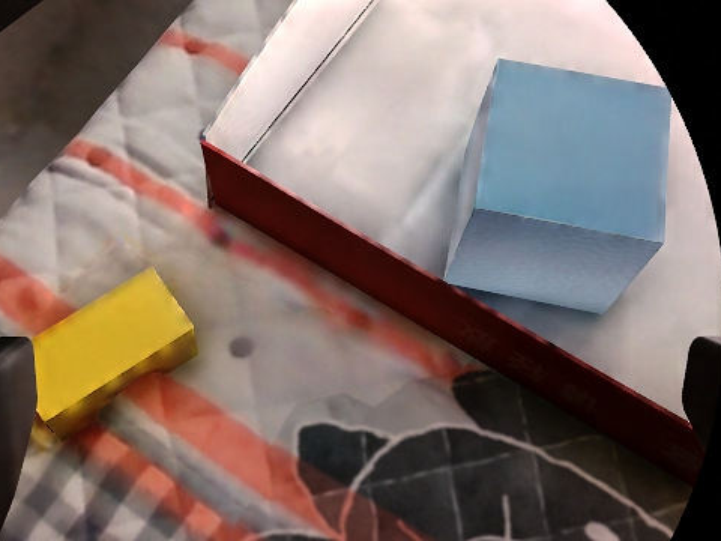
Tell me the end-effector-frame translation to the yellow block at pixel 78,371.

7.2 centimeters left, 7.5 centimeters down and 16.9 centimeters forward

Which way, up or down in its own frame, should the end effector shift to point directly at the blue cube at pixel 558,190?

down

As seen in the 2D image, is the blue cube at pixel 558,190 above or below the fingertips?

above

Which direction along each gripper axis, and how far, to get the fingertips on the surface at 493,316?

6.5 centimeters right, 5.3 centimeters down and 16.5 centimeters forward

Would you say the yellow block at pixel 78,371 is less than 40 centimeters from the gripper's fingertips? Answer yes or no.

yes

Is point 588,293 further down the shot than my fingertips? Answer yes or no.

no

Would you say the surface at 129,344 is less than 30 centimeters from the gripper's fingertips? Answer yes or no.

yes

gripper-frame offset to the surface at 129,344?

5.5 centimeters left, 6.8 centimeters down and 17.5 centimeters forward

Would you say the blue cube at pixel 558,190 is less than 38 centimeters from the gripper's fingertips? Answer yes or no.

yes

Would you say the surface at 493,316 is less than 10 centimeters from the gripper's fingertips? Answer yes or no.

no

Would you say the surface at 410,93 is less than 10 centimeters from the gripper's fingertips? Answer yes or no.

no

